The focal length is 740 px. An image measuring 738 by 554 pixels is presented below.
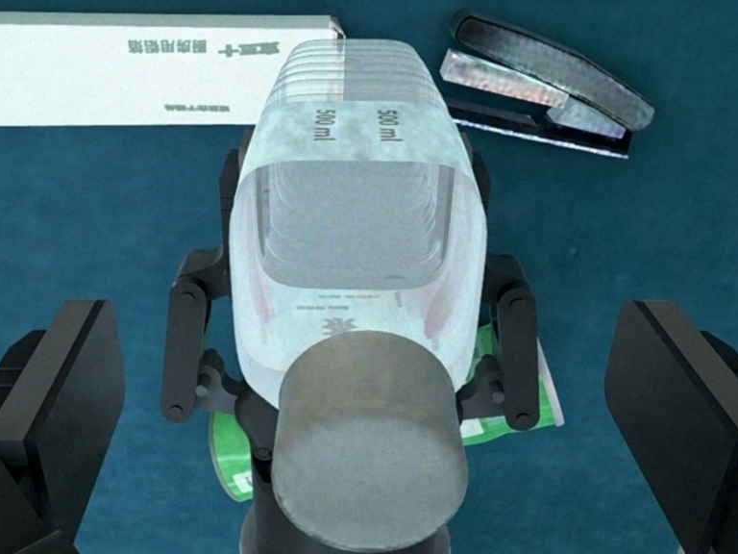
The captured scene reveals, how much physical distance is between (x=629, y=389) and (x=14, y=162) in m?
0.386

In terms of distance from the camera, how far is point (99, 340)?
0.373 ft

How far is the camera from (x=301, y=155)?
0.550 ft

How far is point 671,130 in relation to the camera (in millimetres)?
414

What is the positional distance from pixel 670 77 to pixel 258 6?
0.219 m

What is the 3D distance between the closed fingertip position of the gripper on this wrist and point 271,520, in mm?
163

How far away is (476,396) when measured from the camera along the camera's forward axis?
0.271 meters

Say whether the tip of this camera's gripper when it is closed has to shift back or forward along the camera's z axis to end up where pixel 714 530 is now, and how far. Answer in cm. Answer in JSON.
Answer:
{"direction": "back", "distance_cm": 3.3}

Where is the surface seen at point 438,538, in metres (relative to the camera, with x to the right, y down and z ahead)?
(0.029, 0.109, 0.310)

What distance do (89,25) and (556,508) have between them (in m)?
0.444

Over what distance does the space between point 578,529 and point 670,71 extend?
1.100ft

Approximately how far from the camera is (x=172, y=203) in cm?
42.5

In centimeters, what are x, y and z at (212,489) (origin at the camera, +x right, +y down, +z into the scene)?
(-11.4, 15.5, 53.3)

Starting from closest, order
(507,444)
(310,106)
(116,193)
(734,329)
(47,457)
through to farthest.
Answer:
(47,457) → (310,106) → (116,193) → (734,329) → (507,444)

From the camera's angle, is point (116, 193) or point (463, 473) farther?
point (116, 193)

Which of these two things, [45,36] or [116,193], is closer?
[45,36]

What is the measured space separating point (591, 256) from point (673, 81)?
4.20 inches

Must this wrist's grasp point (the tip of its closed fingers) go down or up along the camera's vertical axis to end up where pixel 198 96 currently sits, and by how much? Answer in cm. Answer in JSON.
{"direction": "up", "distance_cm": 9.6}

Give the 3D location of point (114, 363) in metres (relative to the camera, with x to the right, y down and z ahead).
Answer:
(-0.043, 0.015, 0.122)

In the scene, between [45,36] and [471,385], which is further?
[45,36]

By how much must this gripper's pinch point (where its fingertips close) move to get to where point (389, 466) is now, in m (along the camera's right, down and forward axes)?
(0.004, 0.020, -0.019)

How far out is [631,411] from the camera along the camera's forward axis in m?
0.123

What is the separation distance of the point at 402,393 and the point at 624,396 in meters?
0.039

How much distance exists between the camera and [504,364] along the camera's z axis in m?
0.255

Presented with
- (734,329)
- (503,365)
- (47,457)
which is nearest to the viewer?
(47,457)

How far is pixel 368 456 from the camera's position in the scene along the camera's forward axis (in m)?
0.114

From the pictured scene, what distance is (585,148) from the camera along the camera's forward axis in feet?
1.277
